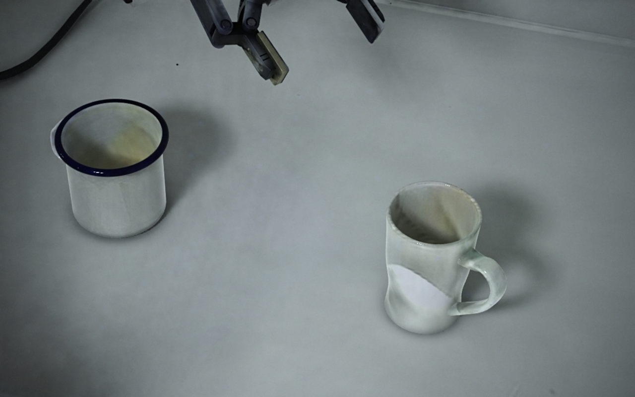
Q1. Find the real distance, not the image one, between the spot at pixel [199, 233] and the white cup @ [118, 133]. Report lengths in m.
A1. around 0.111 metres

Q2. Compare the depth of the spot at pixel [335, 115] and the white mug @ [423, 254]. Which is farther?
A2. the spot at pixel [335, 115]

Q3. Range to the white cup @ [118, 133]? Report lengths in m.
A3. around 1.110 metres

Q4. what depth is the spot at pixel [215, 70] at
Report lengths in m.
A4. around 1.259 metres

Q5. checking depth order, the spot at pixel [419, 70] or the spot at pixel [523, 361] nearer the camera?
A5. the spot at pixel [523, 361]

